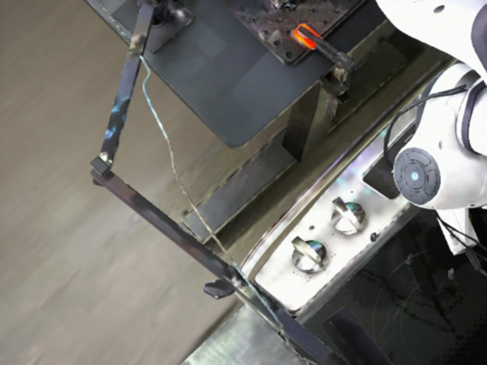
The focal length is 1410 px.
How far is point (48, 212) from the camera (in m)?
2.98
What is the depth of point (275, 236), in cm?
219.7
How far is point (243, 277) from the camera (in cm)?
183.5
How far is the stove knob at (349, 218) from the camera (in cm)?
213.6
